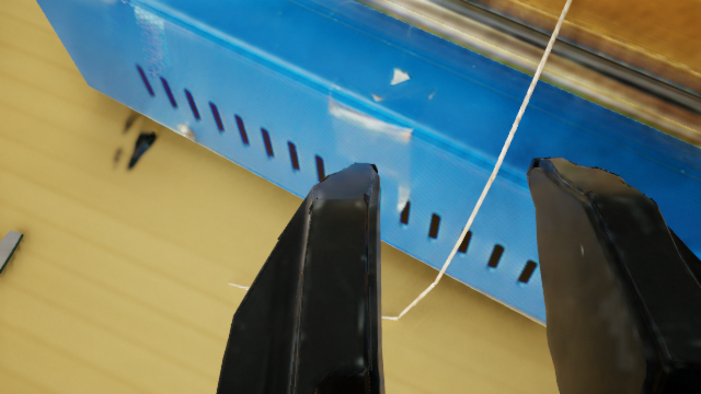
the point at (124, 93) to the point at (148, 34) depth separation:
53 mm
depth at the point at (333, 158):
210 mm
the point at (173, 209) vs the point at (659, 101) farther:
the point at (173, 209)
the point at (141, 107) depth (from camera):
263 mm
